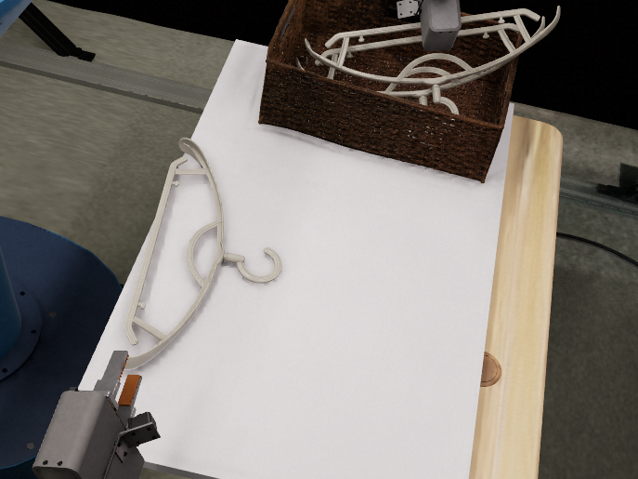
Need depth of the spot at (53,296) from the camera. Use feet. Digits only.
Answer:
5.8
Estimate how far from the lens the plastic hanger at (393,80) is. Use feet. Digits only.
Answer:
5.1
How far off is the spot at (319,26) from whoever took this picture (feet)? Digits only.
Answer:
5.6
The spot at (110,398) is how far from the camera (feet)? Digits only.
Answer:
3.2
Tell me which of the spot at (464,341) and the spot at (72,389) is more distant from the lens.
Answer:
spot at (464,341)
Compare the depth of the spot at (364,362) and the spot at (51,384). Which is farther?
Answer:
spot at (51,384)
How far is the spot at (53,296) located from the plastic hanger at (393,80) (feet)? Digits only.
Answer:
2.4
